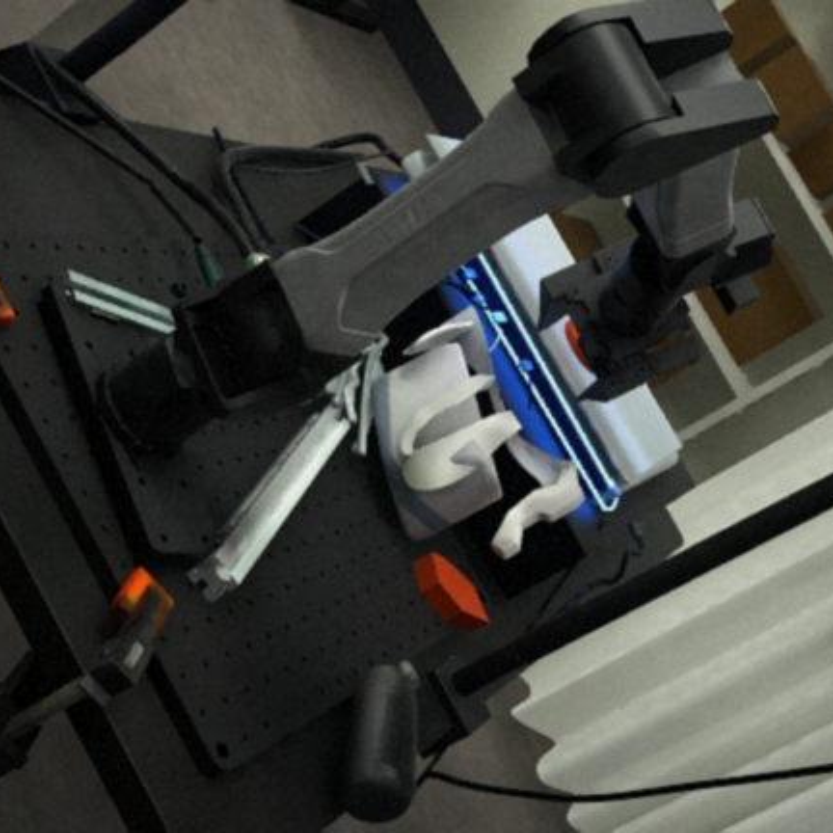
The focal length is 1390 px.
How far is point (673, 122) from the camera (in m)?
0.77
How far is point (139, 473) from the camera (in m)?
0.87
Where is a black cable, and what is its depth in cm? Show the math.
Pixel: (162, 166)
Endpoints: (35, 46), (253, 252)
Apparent size = √((253 − 35)² + (252 − 46)²) = 300 px
True size ≈ 23.5 cm
Depth = focal length × true size ÷ apparent size = 1390 × 23.5 ÷ 300 = 108.9 cm
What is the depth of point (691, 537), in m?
2.76
